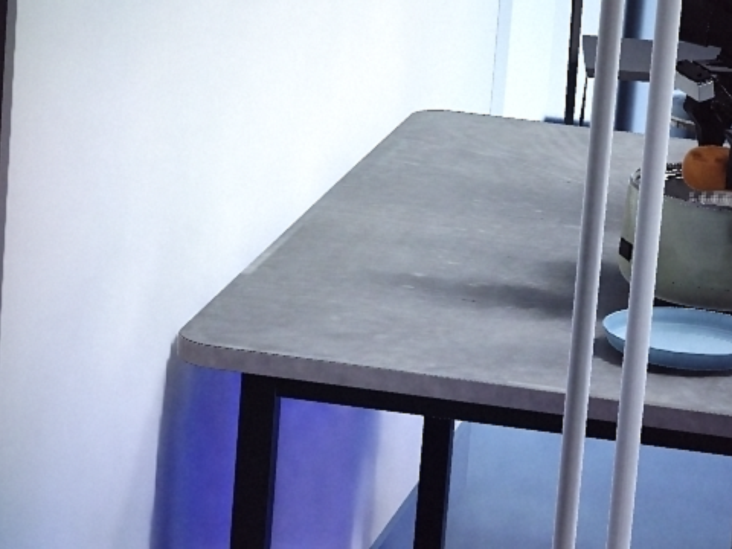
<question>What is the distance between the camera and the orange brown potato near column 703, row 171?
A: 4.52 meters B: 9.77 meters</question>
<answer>A</answer>
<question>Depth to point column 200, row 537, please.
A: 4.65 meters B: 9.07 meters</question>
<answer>A</answer>
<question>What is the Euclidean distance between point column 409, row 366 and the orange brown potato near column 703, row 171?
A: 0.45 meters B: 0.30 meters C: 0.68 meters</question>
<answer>A</answer>
